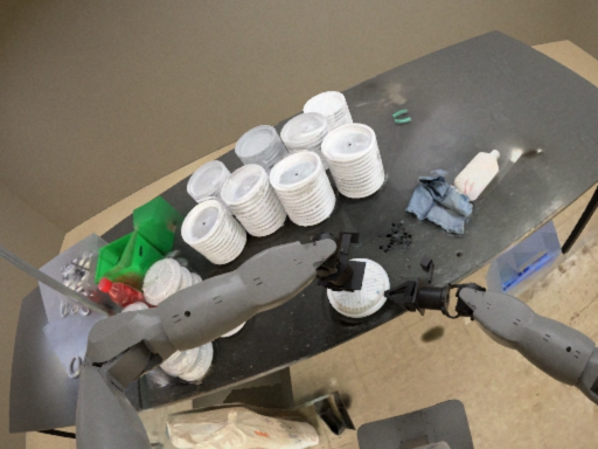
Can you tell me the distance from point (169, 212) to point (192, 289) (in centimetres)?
82.7

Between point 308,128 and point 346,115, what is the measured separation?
0.596 feet

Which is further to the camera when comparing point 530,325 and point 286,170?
point 286,170

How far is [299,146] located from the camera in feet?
3.267

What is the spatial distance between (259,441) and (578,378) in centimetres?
108.0

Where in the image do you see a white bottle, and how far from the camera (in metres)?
(487,168), 0.782 metres

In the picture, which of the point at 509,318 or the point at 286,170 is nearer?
the point at 509,318

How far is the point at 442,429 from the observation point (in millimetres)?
1029

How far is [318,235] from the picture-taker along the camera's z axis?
568 millimetres

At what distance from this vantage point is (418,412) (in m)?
1.117

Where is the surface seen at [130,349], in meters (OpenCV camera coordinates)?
(-0.281, 0.207, 0.430)

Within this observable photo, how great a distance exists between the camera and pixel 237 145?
3.707 ft

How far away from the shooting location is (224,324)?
0.480 m

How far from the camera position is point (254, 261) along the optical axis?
514 millimetres

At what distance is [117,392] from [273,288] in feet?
1.059

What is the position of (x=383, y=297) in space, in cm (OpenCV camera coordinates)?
(21.7, 18.7, 75.2)

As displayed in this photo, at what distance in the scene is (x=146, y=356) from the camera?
0.464 metres

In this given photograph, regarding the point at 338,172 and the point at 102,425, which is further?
the point at 338,172
